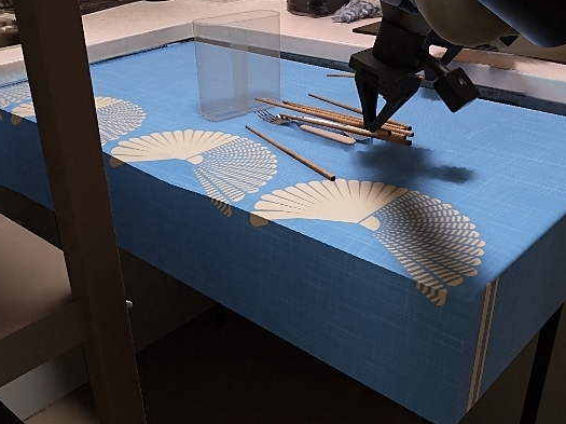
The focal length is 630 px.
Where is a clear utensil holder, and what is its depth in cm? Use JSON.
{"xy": [224, 53], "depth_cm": 93.9}
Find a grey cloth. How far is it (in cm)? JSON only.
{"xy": [358, 12], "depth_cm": 141.2}
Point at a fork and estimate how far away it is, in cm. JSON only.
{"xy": [304, 127], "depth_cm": 92.9}
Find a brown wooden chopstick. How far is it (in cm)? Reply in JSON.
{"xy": [320, 115], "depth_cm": 86.6}
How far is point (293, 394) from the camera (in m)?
1.528
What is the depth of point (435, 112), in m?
1.000
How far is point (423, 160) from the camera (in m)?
0.832
